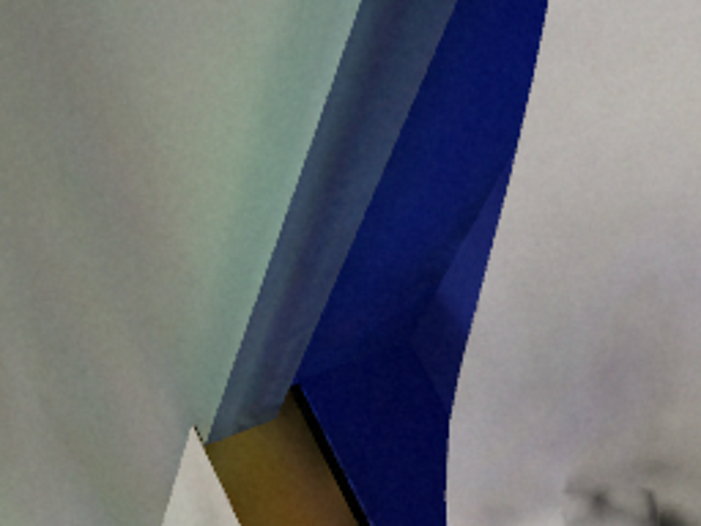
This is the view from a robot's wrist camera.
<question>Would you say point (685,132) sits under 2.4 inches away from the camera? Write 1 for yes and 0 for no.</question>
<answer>0</answer>
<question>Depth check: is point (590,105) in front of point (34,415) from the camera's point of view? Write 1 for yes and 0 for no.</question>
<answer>1</answer>
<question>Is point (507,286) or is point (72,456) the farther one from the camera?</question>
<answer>point (72,456)</answer>
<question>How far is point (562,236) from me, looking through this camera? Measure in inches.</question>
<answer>4.5 inches</answer>
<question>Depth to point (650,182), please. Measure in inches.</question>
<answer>4.2 inches</answer>
